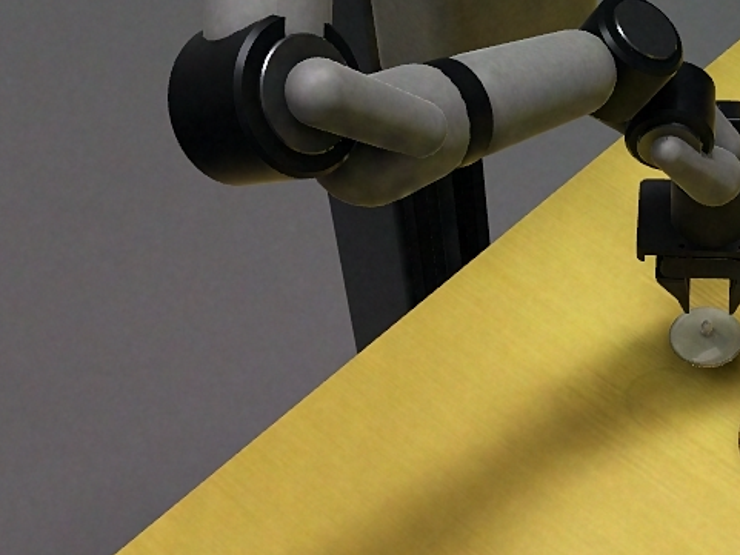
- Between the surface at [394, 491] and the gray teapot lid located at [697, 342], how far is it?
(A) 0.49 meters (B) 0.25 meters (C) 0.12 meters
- (B) 0.25 meters
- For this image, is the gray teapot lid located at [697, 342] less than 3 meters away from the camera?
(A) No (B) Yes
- (B) Yes
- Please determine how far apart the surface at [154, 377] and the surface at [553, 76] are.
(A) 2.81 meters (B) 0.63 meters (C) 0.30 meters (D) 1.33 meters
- (D) 1.33 meters
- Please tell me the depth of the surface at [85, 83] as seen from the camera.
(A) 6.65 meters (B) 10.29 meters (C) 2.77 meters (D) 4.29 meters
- (C) 2.77 meters
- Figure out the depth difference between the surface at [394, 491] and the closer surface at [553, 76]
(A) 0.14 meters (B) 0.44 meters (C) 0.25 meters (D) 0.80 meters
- (C) 0.25 meters
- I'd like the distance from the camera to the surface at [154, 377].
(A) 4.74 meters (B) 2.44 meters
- (B) 2.44 meters
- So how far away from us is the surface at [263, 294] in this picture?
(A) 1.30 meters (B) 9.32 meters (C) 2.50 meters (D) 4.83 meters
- (C) 2.50 meters
